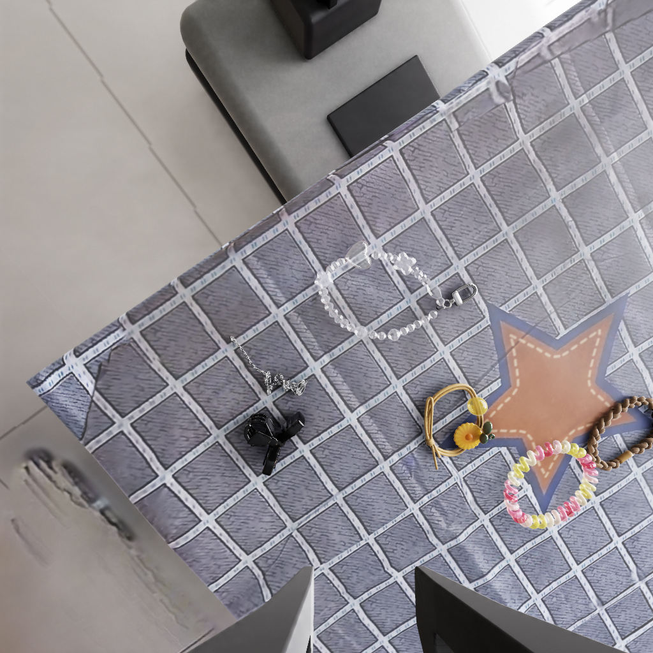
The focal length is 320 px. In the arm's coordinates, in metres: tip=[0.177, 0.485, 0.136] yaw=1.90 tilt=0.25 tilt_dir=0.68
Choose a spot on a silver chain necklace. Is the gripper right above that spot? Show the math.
Silver chain necklace: at (282, 379)
Going straight down, the gripper lands at: (325, 406)
Offset right in the picture ≈ -0.029 m
Offset up in the picture ≈ 0.020 m
Picture right, in the arm's axes = (cos(yaw), sin(yaw)) = (cos(1.90), sin(1.90)) = (-0.323, 0.946)
Picture up, in the arm's axes = (-sin(yaw), cos(yaw)) = (-0.946, -0.323)
Move = offset right × picture right + offset up × picture up = -0.029 × (-0.323, 0.946) + 0.020 × (-0.946, -0.323) = (-0.010, -0.034) m
New position = tip + move = (0.177, 0.485) + (-0.010, -0.034) = (0.167, 0.451) m
Distance to move = √((-0.010)² + (-0.034)²) = 0.035 m
Lined up (within 0.02 m)? 0.035 ≥ 0.02, so no
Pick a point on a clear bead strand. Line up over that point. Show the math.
Clear bead strand: at (363, 260)
Going straight down, the gripper lands at: (325, 406)
Offset right in the picture ≈ 0.024 m
Offset up in the picture ≈ 0.098 m
Picture right, in the arm's axes = (cos(yaw), sin(yaw)) = (cos(1.90), sin(1.90)) = (-0.323, 0.946)
Picture up, in the arm's axes = (-sin(yaw), cos(yaw)) = (-0.946, -0.323)
Move = offset right × picture right + offset up × picture up = 0.024 × (-0.323, 0.946) + 0.098 × (-0.946, -0.323) = (-0.100, -0.009) m
New position = tip + move = (0.177, 0.485) + (-0.100, -0.009) = (0.077, 0.476) m
Distance to move = √((-0.100)² + (-0.009)²) = 0.100 m
Lined up to begin with (within 0.02 m)? 0.100 ≥ 0.02, so no
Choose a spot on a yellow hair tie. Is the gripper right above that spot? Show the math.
Yellow hair tie: at (466, 433)
Going straight down, the gripper lands at: (325, 406)
Offset right in the picture ≈ 0.099 m
Offset up in the picture ≈ -0.020 m
Picture right, in the arm's axes = (cos(yaw), sin(yaw)) = (cos(1.90), sin(1.90)) = (-0.323, 0.946)
Picture up, in the arm's axes = (-sin(yaw), cos(yaw)) = (-0.946, -0.323)
Move = offset right × picture right + offset up × picture up = 0.099 × (-0.323, 0.946) + (-0.020) × (-0.946, -0.323) = (-0.013, 0.100) m
New position = tip + move = (0.177, 0.485) + (-0.013, 0.100) = (0.164, 0.585) m
Distance to move = √((-0.013)² + 0.100²) = 0.101 m
Lined up (within 0.02 m)? 0.101 ≥ 0.02, so no
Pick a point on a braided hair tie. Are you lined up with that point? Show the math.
Braided hair tie: at (620, 458)
Going straight down, the gripper lands at: (325, 406)
Offset right in the picture ≈ 0.224 m
Offset up in the picture ≈ -0.047 m
Picture right, in the arm's axes = (cos(yaw), sin(yaw)) = (cos(1.90), sin(1.90)) = (-0.323, 0.946)
Picture up, in the arm's axes = (-sin(yaw), cos(yaw)) = (-0.946, -0.323)
Move = offset right × picture right + offset up × picture up = 0.224 × (-0.323, 0.946) + (-0.047) × (-0.946, -0.323) = (-0.028, 0.227) m
New position = tip + move = (0.177, 0.485) + (-0.028, 0.227) = (0.149, 0.712) m
Distance to move = √((-0.028)² + 0.227²) = 0.229 m
Lined up (within 0.02 m)? 0.229 ≥ 0.02, so no
